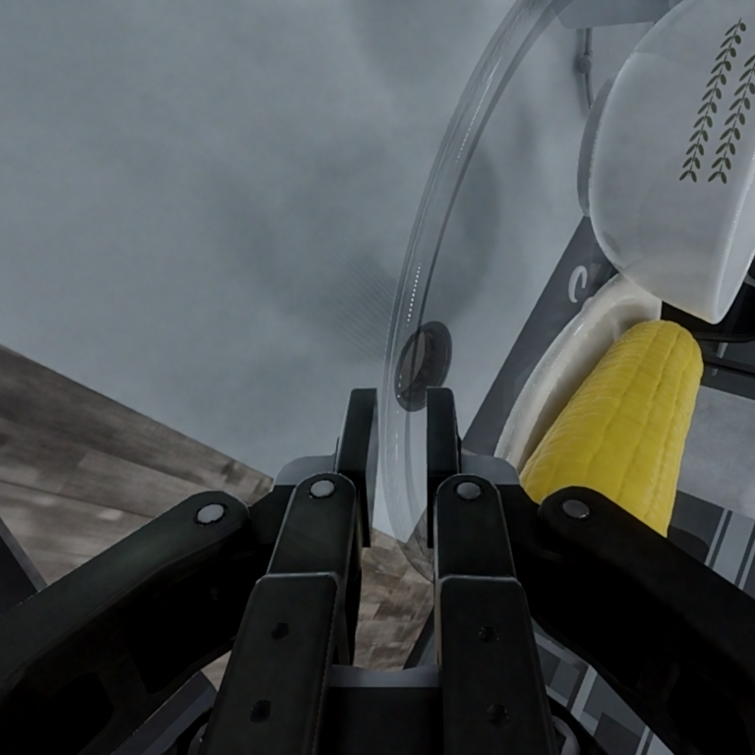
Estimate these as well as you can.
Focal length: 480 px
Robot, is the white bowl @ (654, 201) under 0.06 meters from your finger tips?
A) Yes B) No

B)

